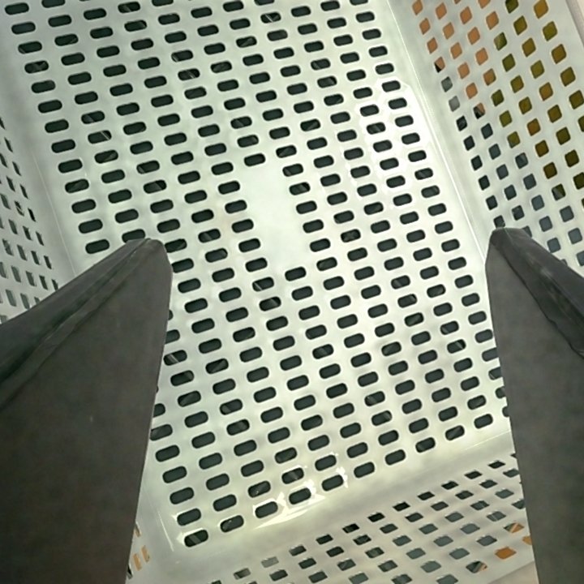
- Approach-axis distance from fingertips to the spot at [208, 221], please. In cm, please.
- Approximately 14.2 cm.
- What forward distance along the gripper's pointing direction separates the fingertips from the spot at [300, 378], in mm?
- About 83 mm, forward only.
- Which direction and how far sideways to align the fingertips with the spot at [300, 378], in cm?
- Roughly 2.3 cm left for the spot at [300, 378].
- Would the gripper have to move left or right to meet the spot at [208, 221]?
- I'd say left.
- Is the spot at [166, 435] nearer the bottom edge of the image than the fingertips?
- Yes.
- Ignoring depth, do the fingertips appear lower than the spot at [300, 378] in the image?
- No.
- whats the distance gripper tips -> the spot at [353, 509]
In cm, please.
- Approximately 25.8 cm.
